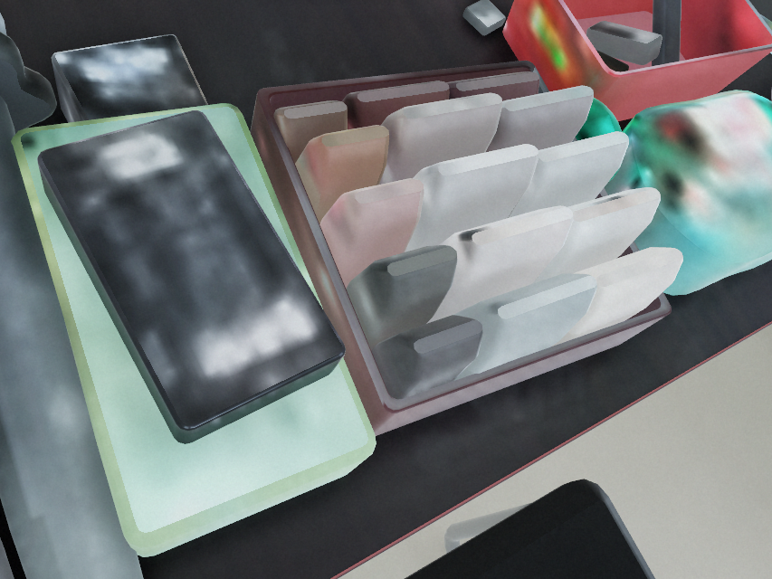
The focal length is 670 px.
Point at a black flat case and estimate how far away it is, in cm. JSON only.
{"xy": [190, 317], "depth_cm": 20.8}
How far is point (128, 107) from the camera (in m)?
0.264
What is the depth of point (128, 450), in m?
0.205
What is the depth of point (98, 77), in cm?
26.5
